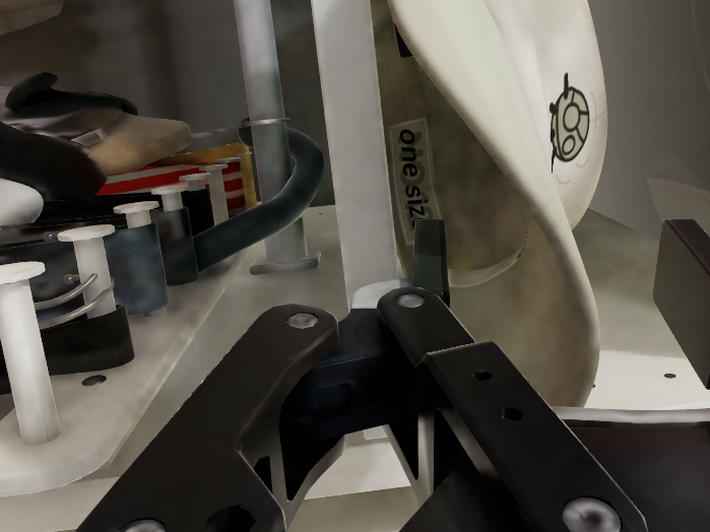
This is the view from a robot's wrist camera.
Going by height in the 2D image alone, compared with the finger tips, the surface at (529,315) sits lower.
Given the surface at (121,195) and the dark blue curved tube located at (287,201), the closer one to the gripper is the dark blue curved tube located at (287,201).
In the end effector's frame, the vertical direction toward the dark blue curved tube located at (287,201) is down.
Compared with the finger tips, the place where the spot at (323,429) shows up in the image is lower.
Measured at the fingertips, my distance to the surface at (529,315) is 0.038 meters.
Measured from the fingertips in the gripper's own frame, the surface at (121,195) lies 0.232 meters left, 0.098 meters down and 0.296 meters forward.
